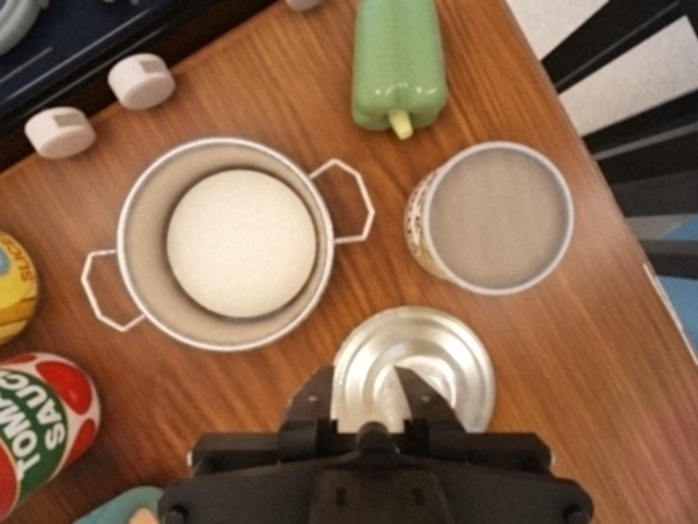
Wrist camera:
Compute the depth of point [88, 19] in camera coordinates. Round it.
About 0.19 m.
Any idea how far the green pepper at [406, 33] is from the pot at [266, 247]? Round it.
About 0.12 m.
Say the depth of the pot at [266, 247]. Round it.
About 0.23 m.
